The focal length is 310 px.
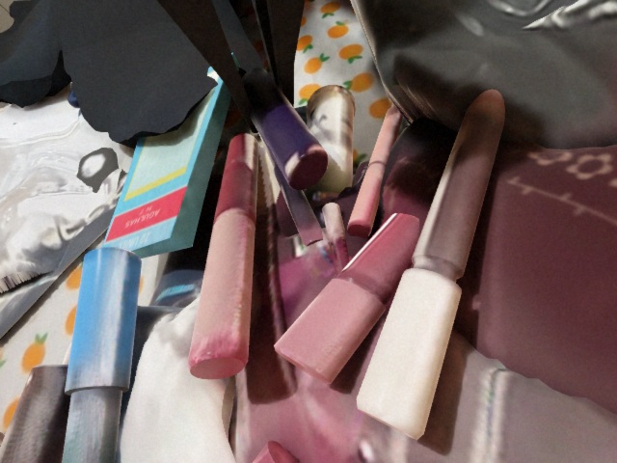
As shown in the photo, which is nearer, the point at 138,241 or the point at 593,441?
the point at 593,441

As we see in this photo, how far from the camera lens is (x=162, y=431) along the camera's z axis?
0.083 m

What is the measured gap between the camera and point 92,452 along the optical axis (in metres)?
0.085

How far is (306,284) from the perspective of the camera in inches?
4.04

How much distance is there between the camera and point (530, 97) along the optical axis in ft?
0.350

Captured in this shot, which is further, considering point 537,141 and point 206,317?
point 537,141

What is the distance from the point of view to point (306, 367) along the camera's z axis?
0.074 m

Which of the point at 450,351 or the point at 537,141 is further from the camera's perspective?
the point at 537,141

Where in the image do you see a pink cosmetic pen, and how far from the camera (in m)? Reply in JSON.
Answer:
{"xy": [391, 119], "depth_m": 0.156}

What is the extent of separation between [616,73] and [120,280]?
0.168m

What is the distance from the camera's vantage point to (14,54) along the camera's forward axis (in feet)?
1.032

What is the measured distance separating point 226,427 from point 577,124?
0.141 metres

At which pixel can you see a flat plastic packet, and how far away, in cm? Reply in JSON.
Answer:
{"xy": [12, 314], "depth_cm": 20.5}

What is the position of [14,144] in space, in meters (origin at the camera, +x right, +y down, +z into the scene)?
(-0.273, -0.081, 0.287)

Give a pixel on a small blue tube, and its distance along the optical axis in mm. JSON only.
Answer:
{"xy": [83, 421], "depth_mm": 87}

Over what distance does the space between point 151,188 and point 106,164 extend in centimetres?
12.5

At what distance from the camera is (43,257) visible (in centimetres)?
21.4

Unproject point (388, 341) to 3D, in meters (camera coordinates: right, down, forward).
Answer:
(0.018, 0.025, 0.069)

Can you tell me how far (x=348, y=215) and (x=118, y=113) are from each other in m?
0.204

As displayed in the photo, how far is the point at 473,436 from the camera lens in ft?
0.222

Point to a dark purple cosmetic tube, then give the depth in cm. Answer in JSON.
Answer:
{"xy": [261, 86], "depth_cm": 16.0}
